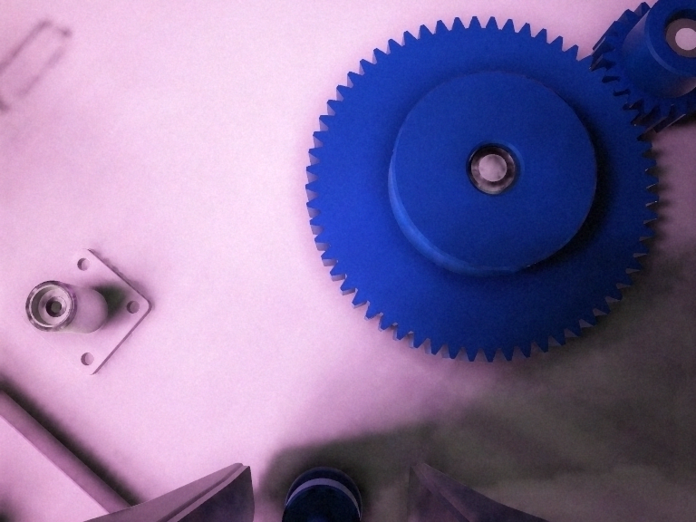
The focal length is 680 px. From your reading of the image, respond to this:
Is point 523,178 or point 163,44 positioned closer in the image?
point 523,178

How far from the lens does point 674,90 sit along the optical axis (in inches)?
4.66

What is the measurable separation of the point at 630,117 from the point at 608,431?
57 millimetres

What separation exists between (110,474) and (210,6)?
9.1 cm

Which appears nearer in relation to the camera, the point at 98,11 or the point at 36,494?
the point at 36,494

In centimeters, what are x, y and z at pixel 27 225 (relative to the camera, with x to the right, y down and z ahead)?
(-6.1, -0.7, 13.0)

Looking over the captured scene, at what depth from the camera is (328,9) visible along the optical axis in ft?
0.445

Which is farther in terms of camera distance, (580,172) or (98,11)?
(98,11)

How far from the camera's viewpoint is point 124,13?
0.135 meters

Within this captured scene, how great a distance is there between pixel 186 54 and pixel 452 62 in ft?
0.171

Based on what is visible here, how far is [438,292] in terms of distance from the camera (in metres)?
0.118

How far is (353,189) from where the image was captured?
0.120 meters

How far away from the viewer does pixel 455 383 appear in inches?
4.97

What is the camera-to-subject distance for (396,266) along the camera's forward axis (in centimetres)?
11.9

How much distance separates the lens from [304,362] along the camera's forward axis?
127 millimetres

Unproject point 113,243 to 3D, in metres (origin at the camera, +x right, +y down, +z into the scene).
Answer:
(-0.044, -0.003, 0.129)

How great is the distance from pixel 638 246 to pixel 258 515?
8.3cm
